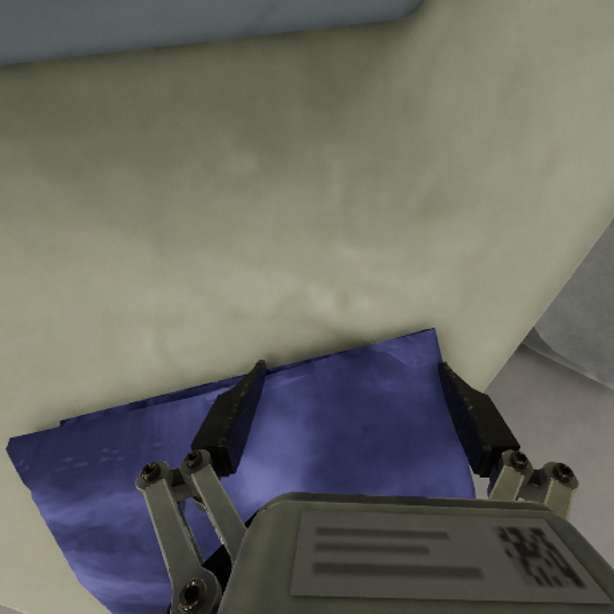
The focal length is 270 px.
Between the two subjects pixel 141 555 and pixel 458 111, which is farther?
pixel 141 555

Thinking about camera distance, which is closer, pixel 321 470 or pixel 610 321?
pixel 321 470

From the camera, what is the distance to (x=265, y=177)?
0.153 metres

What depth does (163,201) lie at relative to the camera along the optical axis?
0.165 metres

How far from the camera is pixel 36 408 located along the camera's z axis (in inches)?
8.43

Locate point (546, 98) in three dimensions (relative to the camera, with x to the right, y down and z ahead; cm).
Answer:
(12.5, -10.9, 12.0)

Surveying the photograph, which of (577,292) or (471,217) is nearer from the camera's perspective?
(471,217)

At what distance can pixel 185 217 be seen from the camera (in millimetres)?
166

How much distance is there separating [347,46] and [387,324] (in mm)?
148

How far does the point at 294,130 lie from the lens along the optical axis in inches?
5.69

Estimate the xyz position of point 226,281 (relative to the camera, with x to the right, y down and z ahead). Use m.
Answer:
(-0.045, -0.016, 0.171)

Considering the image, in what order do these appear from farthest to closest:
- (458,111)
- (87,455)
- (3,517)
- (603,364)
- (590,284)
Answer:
1. (603,364)
2. (590,284)
3. (3,517)
4. (87,455)
5. (458,111)

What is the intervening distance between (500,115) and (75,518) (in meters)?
0.350

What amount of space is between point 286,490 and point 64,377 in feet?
0.537

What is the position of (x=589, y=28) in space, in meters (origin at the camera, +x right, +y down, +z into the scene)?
(0.140, -0.138, 0.110)

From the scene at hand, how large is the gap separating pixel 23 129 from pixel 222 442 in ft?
0.651

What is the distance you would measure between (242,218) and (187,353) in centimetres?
9.3

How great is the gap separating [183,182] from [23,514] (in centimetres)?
27.9

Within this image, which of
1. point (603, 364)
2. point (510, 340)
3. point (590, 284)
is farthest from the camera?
point (603, 364)

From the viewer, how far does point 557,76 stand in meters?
0.117

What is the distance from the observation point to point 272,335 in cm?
17.5

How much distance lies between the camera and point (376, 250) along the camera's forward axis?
0.152 meters

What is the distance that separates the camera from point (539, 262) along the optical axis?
138mm
